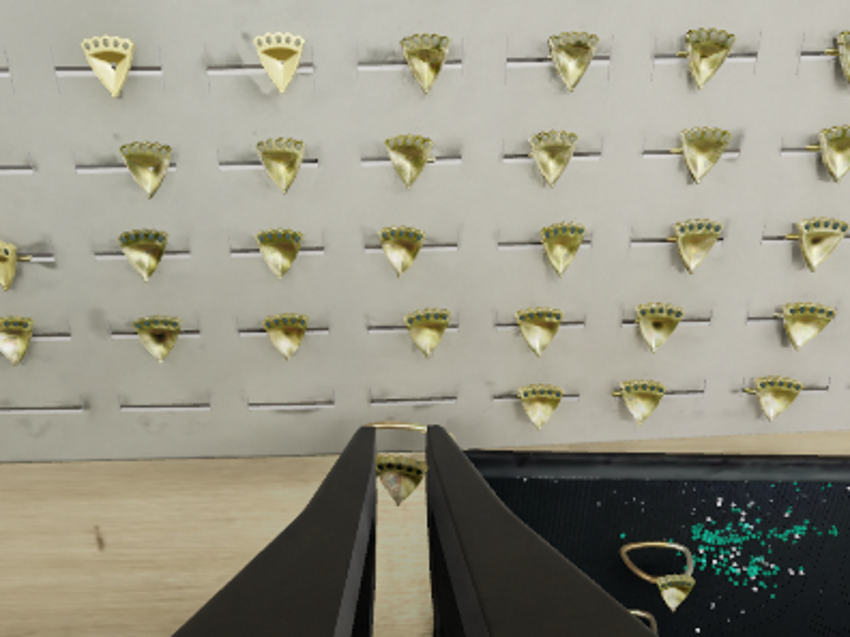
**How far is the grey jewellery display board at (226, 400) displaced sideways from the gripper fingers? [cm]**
Close to 3.9cm to the left.

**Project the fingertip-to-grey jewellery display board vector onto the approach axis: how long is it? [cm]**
2.2cm from the fingertips.

